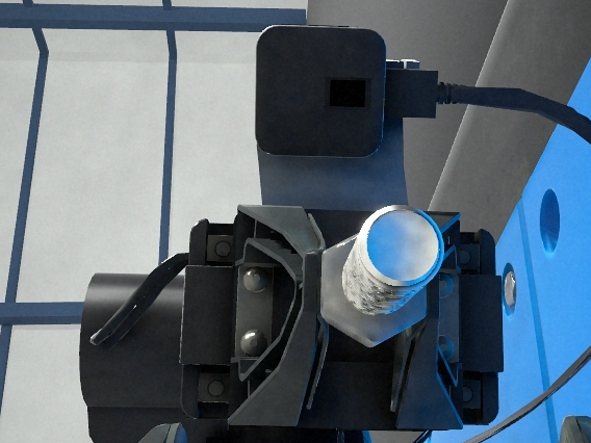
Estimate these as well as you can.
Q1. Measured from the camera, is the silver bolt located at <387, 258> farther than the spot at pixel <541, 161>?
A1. No

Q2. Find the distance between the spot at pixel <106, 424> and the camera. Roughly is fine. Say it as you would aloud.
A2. Thirty-six centimetres

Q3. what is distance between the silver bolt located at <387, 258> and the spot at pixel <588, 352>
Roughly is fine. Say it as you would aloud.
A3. Twenty-seven centimetres

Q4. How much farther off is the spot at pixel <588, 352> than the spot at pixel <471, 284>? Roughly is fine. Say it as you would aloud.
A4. Eleven centimetres

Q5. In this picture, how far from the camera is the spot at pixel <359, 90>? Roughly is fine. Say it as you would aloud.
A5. Thirty centimetres

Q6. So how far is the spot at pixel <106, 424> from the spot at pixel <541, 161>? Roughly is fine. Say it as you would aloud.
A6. Thirty-two centimetres

